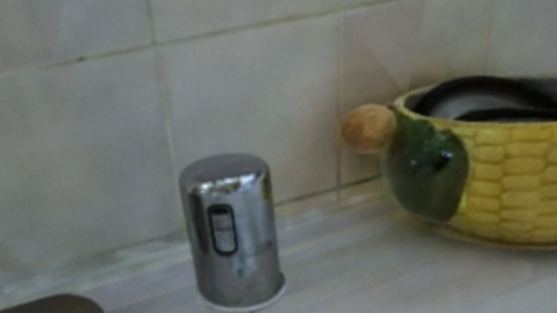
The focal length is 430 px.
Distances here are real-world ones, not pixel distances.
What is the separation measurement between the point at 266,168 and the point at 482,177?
10.2cm

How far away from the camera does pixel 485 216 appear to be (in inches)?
9.29

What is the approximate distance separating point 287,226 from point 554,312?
0.130 m

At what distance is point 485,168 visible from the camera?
225mm

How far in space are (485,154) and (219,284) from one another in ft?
0.437

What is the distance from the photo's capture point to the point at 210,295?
0.651ft

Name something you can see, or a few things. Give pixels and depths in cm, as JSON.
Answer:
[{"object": "silver air gap cap", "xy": [243, 228], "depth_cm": 18.5}]

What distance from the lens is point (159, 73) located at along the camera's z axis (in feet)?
0.734

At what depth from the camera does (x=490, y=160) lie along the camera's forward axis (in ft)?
0.732

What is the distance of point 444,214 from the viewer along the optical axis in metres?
0.242

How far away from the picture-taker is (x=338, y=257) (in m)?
0.240

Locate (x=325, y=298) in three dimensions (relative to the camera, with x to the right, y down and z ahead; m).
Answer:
(0.018, 0.068, 0.207)

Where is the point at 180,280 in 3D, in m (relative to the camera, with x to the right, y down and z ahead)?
(-0.056, 0.068, 0.222)

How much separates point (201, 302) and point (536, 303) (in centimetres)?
15.0

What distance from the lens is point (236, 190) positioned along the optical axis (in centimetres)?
17.9
